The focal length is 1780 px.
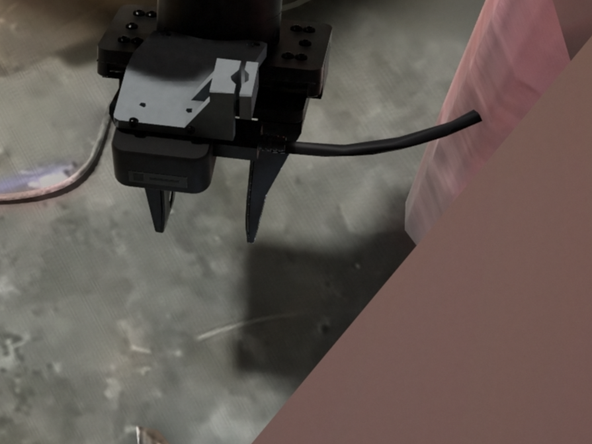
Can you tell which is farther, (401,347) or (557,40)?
(557,40)

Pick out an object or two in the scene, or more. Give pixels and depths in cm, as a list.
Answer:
- thin curved strand (107, 118): 99.1 cm

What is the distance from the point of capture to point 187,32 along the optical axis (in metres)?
0.797

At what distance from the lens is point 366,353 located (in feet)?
1.457

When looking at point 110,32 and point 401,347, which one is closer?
point 401,347

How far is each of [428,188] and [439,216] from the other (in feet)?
0.063

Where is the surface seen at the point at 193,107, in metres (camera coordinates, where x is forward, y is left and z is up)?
(0.752, 0.043, 0.048)

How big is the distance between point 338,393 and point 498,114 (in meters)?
0.329

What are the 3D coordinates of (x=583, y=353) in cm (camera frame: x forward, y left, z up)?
(44.9, -7.2, -3.3)

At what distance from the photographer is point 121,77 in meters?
0.822

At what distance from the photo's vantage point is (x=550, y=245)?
0.461 meters

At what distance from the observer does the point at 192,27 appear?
2.610 feet

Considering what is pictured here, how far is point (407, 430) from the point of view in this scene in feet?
1.433

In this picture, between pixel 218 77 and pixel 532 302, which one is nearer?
pixel 532 302

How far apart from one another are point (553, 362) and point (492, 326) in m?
0.018

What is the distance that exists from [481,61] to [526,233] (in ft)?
0.896

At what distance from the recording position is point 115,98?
2.683 ft

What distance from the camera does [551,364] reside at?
0.447 metres
